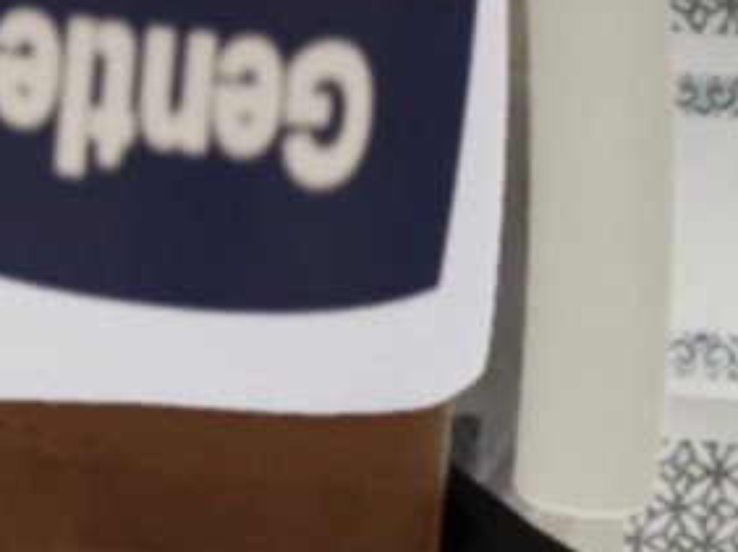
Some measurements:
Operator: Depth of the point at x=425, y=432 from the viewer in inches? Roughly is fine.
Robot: 4 inches.
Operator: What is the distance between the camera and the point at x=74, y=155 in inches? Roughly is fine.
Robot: 3 inches.
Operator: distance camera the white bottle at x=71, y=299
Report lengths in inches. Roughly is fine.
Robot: 3 inches.
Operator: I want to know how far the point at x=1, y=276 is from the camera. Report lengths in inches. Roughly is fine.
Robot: 3 inches.
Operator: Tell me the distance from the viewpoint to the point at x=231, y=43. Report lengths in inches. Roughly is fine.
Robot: 3 inches.
